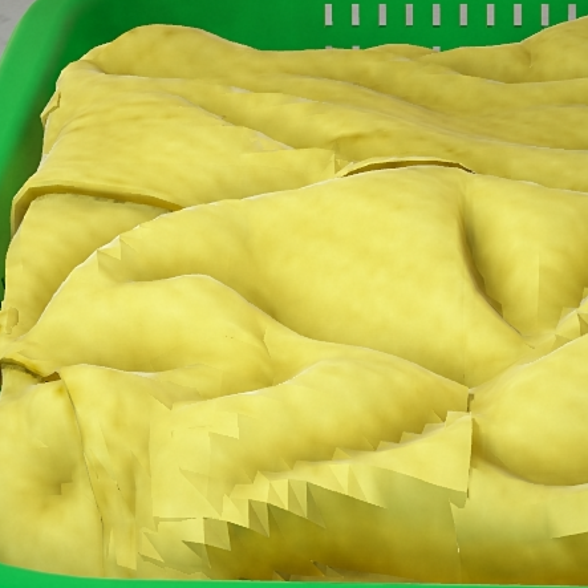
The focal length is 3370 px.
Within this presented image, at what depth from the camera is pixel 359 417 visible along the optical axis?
69.3 cm

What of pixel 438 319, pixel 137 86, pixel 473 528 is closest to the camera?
pixel 473 528

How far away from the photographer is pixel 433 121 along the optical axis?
0.828m

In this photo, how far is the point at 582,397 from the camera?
0.692 m

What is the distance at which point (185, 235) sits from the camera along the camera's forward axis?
2.466 feet

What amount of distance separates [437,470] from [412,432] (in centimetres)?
2.3

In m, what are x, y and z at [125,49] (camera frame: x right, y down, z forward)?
(-0.043, -0.062, 0.858)

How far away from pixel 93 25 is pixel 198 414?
25.0 centimetres

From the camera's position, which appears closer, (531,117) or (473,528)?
(473,528)

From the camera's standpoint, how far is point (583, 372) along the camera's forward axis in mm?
697

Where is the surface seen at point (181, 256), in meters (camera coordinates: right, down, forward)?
(-0.025, -0.008, 0.750)

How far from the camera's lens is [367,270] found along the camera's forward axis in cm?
74.2

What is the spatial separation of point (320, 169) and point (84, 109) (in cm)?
6.7

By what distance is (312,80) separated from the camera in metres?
0.843

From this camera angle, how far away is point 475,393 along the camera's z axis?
71.9 cm

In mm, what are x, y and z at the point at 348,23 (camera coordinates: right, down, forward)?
(15, -76, 950)

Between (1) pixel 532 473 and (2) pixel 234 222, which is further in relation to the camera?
(2) pixel 234 222

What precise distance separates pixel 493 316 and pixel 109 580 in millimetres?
138

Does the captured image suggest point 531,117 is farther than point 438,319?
Yes

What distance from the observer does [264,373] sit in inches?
28.26

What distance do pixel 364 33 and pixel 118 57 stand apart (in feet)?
0.373

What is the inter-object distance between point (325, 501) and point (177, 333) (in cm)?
6.4

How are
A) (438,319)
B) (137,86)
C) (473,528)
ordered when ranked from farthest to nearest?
(137,86)
(438,319)
(473,528)
